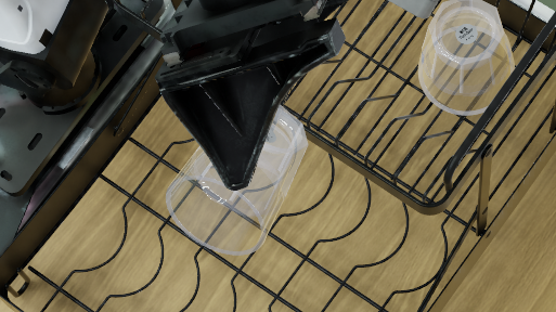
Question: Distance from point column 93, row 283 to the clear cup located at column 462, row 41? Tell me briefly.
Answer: Around 0.40 m.

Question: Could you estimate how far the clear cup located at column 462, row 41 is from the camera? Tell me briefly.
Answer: 1.09 m.

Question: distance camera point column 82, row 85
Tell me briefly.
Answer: Around 1.34 m.

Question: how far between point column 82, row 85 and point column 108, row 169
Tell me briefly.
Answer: About 0.07 m.

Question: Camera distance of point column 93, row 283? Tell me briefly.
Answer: 1.34 m from the camera.

